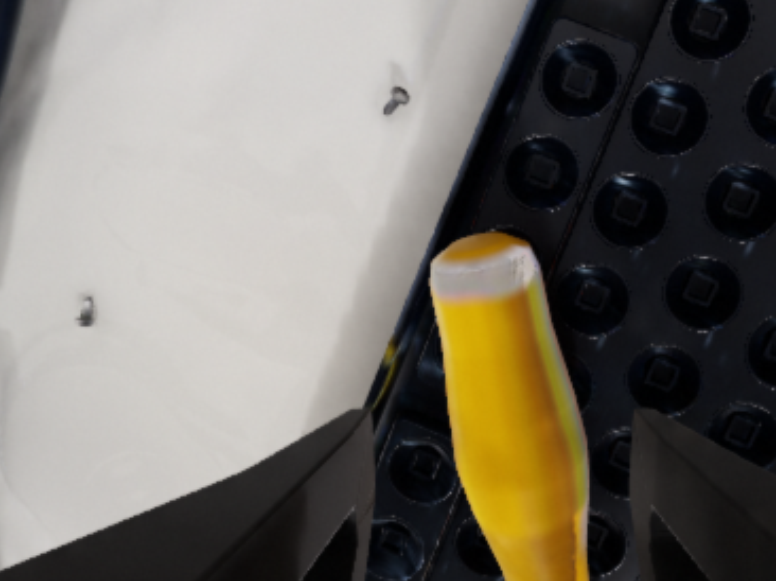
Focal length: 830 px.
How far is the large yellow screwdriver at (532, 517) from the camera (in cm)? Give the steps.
Physical size: about 2.0 cm
Edge pixels: (479, 525), (586, 509)
Apparent size = sqrt((586 - 479)^2 + (525 - 509)^2) = 108 px
Depth = focal length * physical size / apparent size = 830 * 2.0 / 108 = 15.4 cm
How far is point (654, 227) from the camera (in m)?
0.159
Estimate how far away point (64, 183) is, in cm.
19.1
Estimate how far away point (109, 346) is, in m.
0.196
